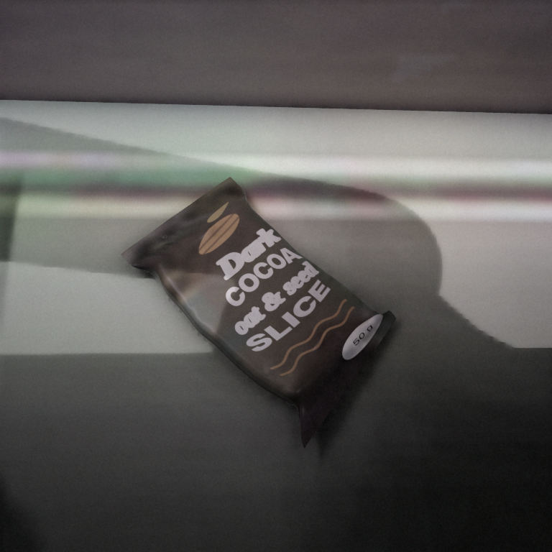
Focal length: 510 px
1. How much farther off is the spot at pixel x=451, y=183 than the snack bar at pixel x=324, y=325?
Around 0.067 metres.
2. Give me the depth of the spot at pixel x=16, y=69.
Around 0.286 metres.
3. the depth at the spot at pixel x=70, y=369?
Around 0.225 metres.
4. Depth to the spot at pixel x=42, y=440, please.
Around 0.209 metres.
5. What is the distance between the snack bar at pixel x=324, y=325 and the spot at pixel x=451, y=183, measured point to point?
Around 0.129 metres.
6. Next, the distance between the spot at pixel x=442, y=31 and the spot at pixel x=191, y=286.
Around 0.195 metres.
